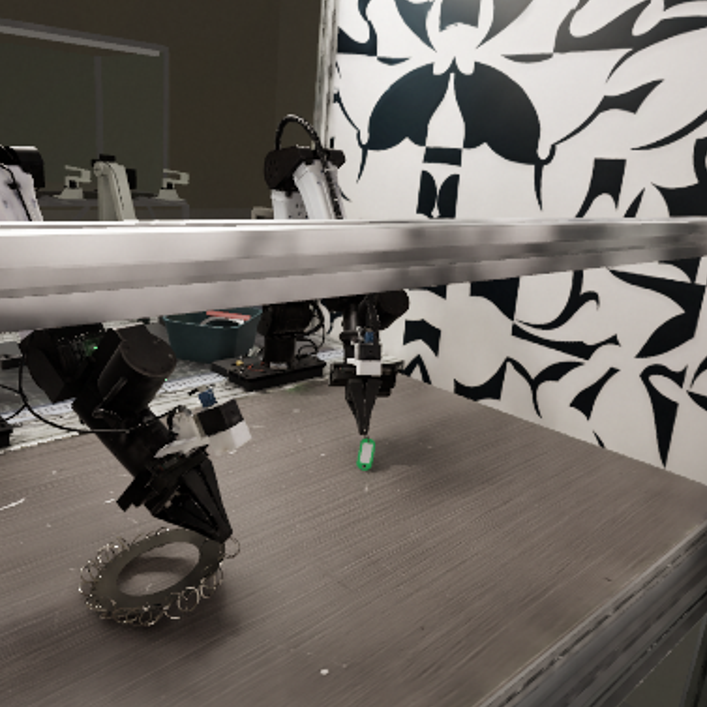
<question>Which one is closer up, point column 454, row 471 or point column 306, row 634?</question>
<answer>Point column 306, row 634</answer>
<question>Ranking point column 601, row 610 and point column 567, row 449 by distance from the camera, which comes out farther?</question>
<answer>Point column 567, row 449</answer>
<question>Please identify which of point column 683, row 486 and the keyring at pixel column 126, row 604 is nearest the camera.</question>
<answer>The keyring at pixel column 126, row 604</answer>
